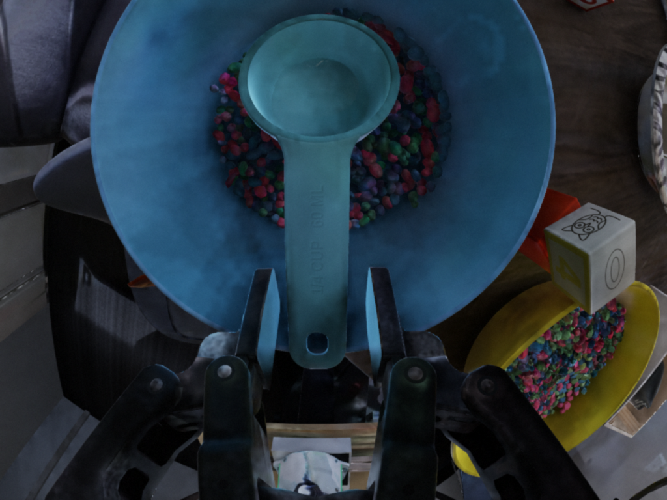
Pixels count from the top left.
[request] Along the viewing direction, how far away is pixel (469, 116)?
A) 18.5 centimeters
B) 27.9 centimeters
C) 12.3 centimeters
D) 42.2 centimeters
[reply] C) 12.3 centimeters
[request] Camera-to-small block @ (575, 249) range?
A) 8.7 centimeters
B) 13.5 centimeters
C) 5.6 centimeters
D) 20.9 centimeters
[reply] A) 8.7 centimeters
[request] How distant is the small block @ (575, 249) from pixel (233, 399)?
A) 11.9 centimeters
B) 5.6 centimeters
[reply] A) 11.9 centimeters
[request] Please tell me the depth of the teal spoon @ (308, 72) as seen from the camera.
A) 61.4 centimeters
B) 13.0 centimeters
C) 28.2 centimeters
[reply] B) 13.0 centimeters
